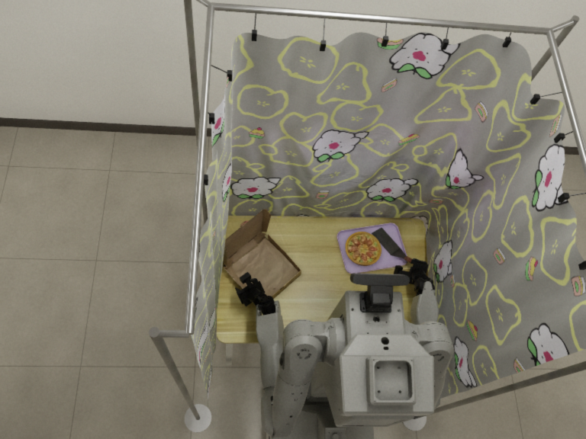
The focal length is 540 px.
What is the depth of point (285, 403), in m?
1.813
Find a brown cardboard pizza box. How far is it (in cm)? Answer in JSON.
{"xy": [238, 239], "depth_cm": 232.9}
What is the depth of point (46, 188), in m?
3.302
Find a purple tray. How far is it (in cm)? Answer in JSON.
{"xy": [389, 228], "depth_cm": 260.9}
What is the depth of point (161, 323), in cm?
303.6
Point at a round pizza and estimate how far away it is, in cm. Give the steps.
Pixel: (360, 250)
Opposite edges: (350, 235), (376, 261)
Size in the image = √((376 − 350)² + (261 − 235)²) = 37 px
Physical size ≈ 16.8 cm
Depth = focal length × physical size ÷ size in the image = 540 × 16.8 ÷ 37 = 245.2 cm
